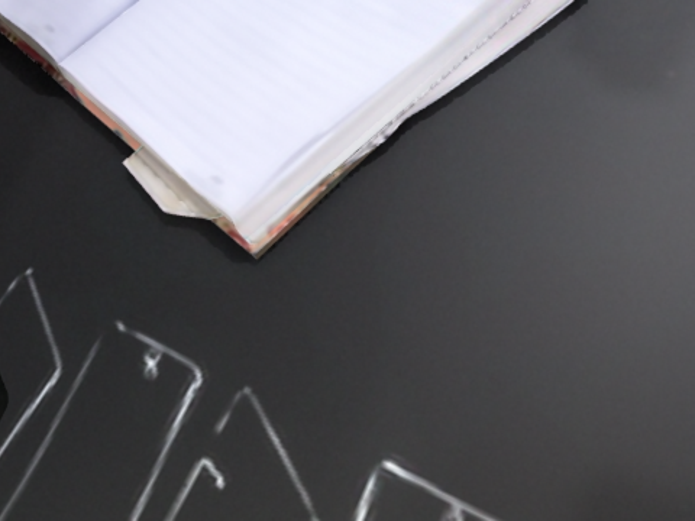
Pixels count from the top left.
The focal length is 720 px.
Can you tell how far point (x=317, y=238) is from the camera? Measure in mm.
=> Around 251 mm.
Can you tell how far point (x=62, y=356) is from the camera? Measure in mm.
=> Around 257 mm.
Can you tell how far point (x=410, y=491) is from the camera? Measure in mm.
=> Around 196 mm.
